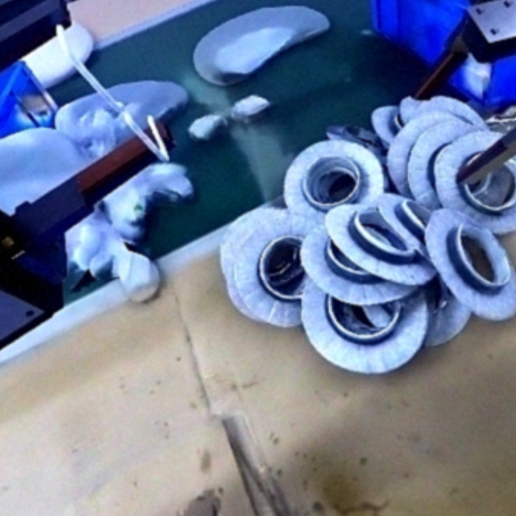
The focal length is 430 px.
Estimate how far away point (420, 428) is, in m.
0.392
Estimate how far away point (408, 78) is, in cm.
74.3
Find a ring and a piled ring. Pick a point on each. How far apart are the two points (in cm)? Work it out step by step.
Ring: at (504, 302), depth ≈ 42.8 cm
Piled ring: at (373, 177), depth ≈ 51.7 cm
Difference across the image ≈ 17.1 cm
Depth difference = 51.7 - 42.8 = 8.9 cm
Total distance = sqrt(difference across the image^2 + depth difference^2) = sqrt(17.1^2 + 8.9^2) = 19.3 cm
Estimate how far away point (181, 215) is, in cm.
64.9
